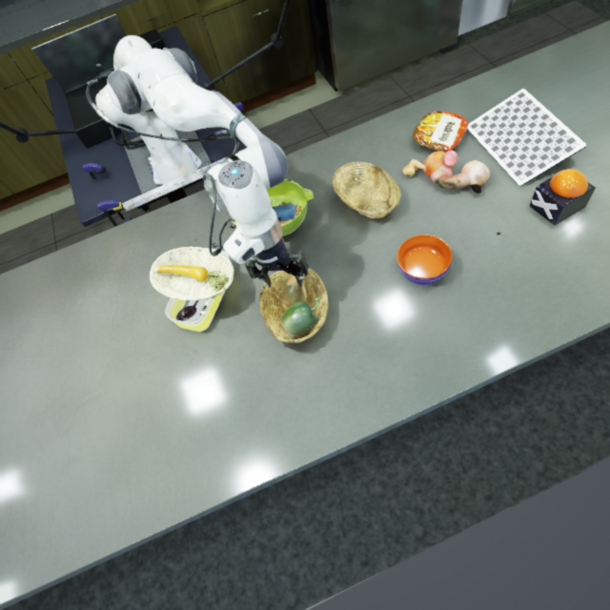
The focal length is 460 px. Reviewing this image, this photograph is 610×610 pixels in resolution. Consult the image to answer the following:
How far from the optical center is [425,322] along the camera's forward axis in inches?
45.33

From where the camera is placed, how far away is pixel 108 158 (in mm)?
1822

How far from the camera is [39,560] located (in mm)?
1004

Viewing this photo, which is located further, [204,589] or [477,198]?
[204,589]

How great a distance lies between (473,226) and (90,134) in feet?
4.987

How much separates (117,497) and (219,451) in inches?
9.95

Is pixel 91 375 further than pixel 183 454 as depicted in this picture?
Yes

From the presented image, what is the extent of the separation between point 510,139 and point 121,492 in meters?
1.444

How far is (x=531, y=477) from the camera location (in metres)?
1.757

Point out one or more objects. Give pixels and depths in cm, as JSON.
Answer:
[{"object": "yellow plastic container", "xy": [210, 311], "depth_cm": 121.9}, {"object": "orange bowl", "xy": [429, 265], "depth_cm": 121.7}, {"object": "tan basket", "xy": [349, 193], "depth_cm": 140.6}, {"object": "food packet", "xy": [437, 129], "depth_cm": 143.6}, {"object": "black box", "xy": [564, 196], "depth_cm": 117.8}]

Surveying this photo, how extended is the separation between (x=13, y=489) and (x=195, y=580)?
94.6cm

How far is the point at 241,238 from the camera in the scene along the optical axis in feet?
3.171

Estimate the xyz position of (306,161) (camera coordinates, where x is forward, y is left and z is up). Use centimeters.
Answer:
(151.4, -0.5, 47.7)

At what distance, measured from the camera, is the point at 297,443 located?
3.435 feet

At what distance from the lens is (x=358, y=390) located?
3.572 feet

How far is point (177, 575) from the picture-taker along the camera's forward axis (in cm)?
177.4

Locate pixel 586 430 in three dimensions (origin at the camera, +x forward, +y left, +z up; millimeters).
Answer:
(1811, -1119, -498)

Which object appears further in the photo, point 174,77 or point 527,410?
point 527,410
